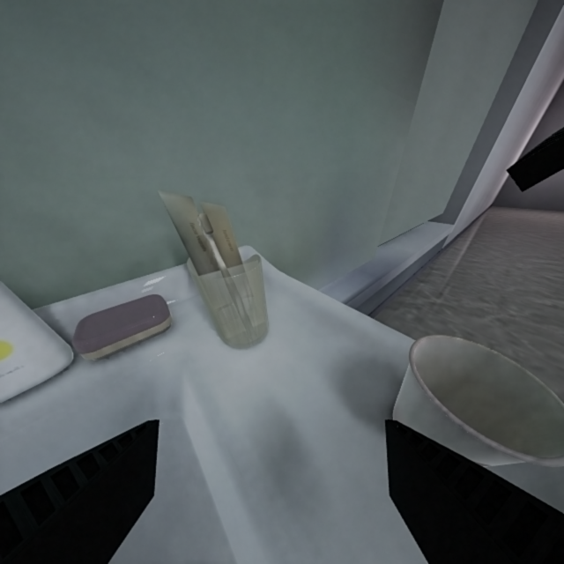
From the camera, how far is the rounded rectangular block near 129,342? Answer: 22.8 cm
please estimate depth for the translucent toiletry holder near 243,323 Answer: 22.2 cm
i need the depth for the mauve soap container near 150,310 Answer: 24.8 cm
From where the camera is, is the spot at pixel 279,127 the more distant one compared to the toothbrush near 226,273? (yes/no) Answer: yes
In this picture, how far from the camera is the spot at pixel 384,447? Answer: 14.7 cm
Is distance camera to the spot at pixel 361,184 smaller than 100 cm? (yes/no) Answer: yes
